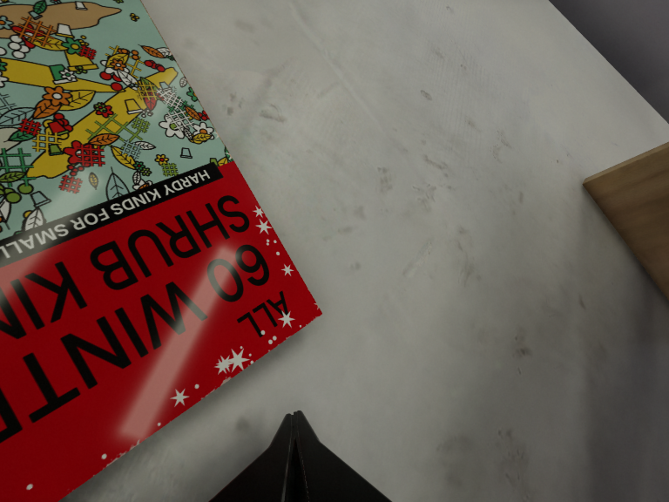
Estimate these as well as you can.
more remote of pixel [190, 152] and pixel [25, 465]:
Pixel [190, 152]
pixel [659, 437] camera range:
30 centimeters
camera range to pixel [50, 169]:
10 centimeters
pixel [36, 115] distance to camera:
11 centimeters
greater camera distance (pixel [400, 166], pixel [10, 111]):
Pixel [400, 166]
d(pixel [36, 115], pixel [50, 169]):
2 centimeters
